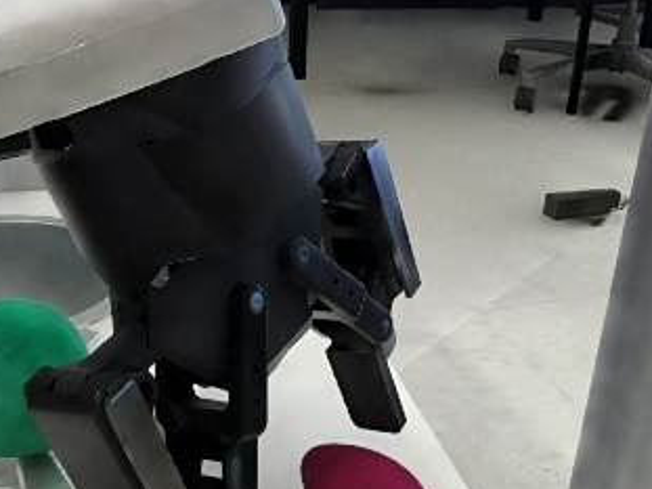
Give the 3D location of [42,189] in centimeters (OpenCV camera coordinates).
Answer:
(-19.2, -3.6, 68.5)

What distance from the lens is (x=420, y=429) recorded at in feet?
1.457

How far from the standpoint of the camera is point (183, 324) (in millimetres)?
264

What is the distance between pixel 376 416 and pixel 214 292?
0.109 metres

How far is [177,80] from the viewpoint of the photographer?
23.4cm

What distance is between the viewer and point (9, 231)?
24.82 inches

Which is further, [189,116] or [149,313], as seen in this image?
[149,313]

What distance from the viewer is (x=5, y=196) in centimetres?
67.3

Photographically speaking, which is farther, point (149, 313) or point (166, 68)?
point (149, 313)

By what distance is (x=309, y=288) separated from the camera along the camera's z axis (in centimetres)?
30.2

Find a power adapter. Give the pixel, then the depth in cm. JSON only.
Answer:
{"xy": [592, 200], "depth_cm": 191.0}

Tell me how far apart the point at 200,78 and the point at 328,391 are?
26.1 centimetres

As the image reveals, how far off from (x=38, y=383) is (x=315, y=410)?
0.218 metres

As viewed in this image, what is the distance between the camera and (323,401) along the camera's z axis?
1.515 feet

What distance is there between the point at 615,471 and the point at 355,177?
15.0 centimetres

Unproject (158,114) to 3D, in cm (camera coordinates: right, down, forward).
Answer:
(-3.9, -3.0, 23.5)

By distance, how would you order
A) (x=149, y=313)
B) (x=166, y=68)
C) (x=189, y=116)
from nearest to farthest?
(x=166, y=68)
(x=189, y=116)
(x=149, y=313)

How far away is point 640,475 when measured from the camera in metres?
0.203
